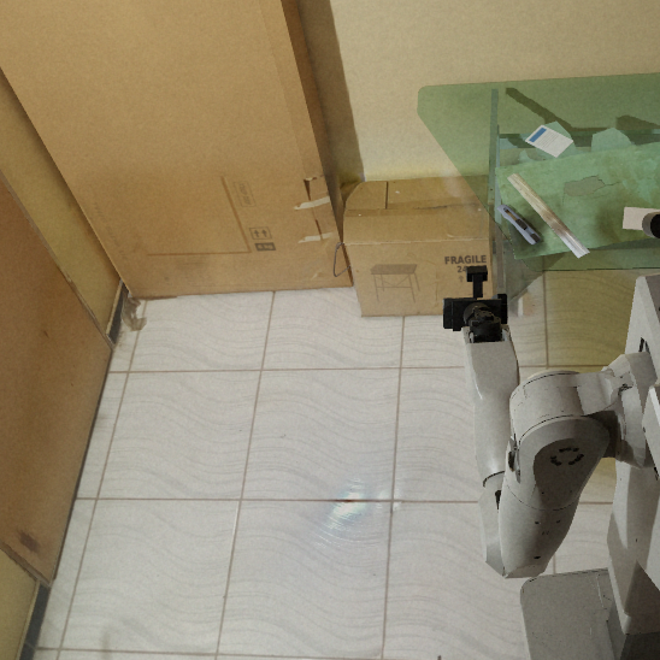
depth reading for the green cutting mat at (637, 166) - 2.29 m
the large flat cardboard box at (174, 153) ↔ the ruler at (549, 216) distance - 1.08 m
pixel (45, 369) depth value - 2.75 m
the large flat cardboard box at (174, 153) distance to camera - 2.69 m
